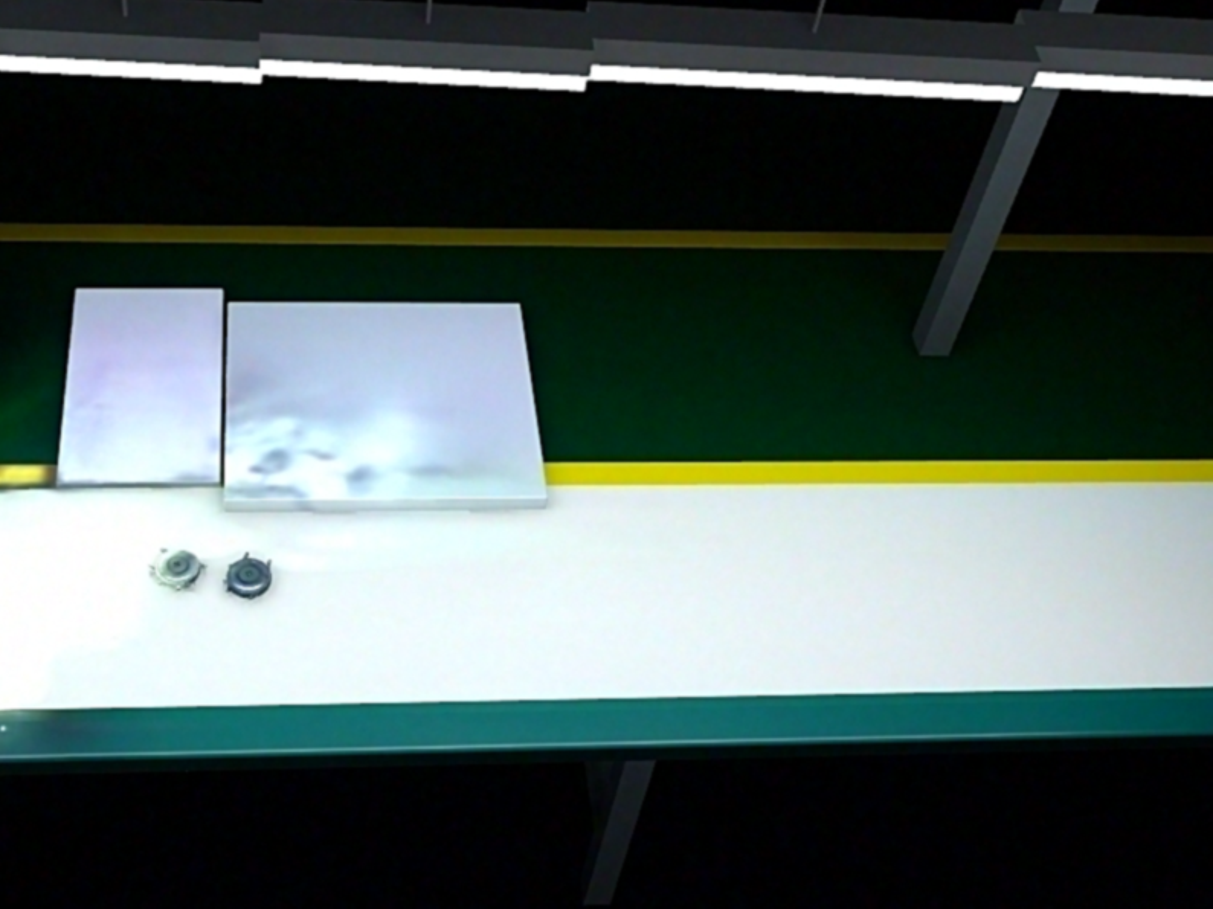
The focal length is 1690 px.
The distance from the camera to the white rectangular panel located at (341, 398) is 6.8 ft.
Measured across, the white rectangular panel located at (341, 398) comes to 1.2 ft.
